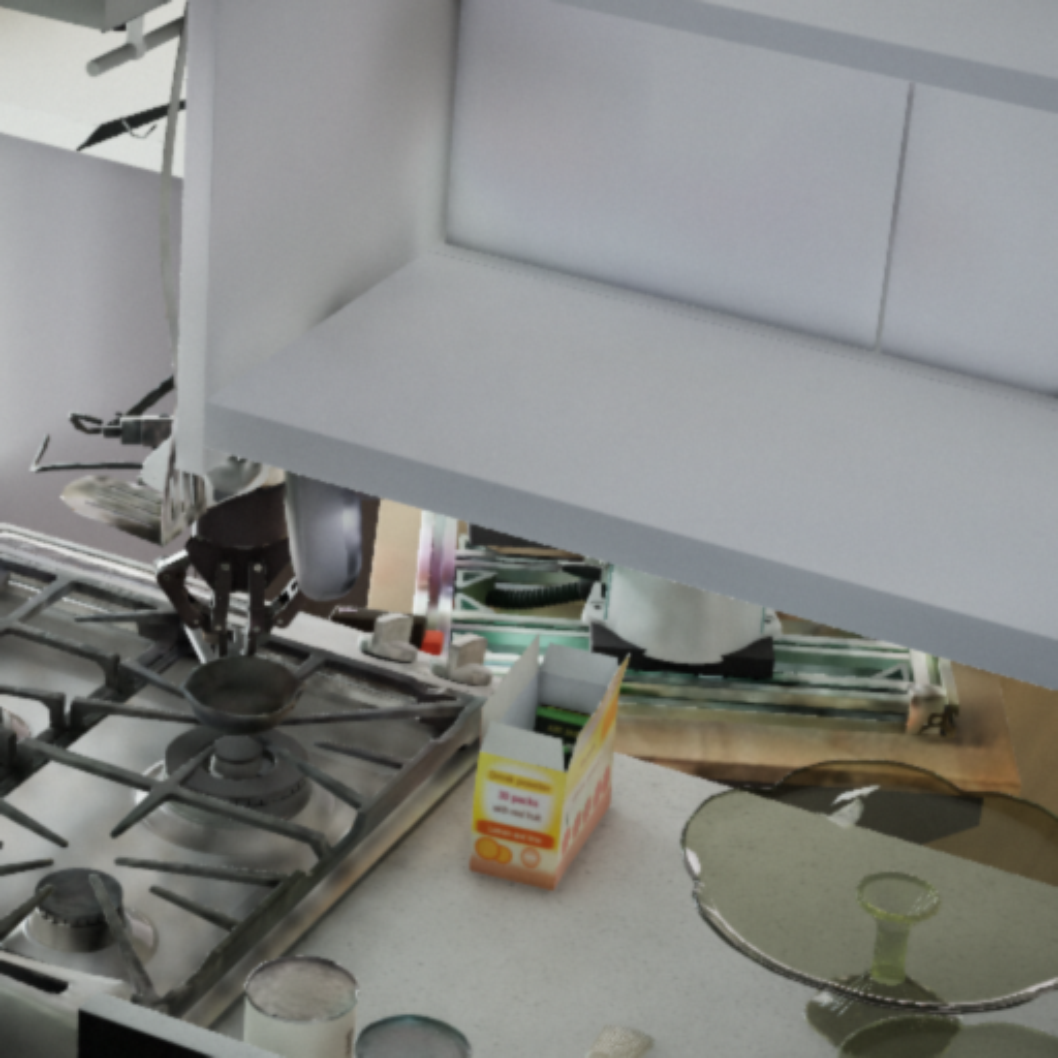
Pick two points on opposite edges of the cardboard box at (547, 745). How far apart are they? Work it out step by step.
Real span ≈ 19.3 cm
Edge pixels: (530, 884), (560, 644)
Span in the image = sqrt((560 - 530)^2 + (884 - 644)^2) = 242 px
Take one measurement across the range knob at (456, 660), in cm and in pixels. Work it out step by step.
Real span ≈ 4.7 cm
Edge pixels: (429, 660), (483, 660)
Span in the image = 483 - 429 = 54 px
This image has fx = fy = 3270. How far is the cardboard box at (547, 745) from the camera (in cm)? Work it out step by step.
Depth = focal length * real span / span in the image = 3270 * 19.3 / 242 = 260.8 cm
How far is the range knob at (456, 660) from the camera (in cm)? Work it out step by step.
Depth = focal length * real span / span in the image = 3270 * 4.7 / 54 = 284.6 cm
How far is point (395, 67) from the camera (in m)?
2.010
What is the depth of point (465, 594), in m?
3.173
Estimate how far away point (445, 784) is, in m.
2.580
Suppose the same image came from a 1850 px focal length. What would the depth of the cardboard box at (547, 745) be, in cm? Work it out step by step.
Depth = focal length * real span / span in the image = 1850 * 19.3 / 242 = 147.5 cm
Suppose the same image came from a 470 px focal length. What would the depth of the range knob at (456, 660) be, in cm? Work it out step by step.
Depth = focal length * real span / span in the image = 470 * 4.7 / 54 = 40.9 cm
